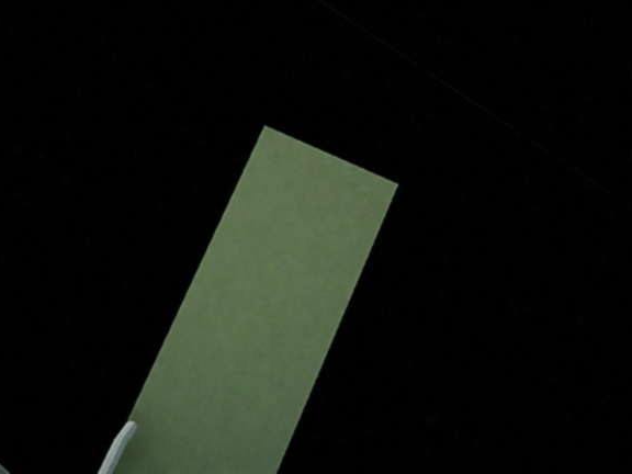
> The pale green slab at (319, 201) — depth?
338 mm.
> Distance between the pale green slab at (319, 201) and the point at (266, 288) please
38 mm.
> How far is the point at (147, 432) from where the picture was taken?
305 mm.
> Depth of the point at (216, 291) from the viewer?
322 mm.
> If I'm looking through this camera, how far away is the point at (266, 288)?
326 mm.
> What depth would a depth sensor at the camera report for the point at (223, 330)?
319 mm.
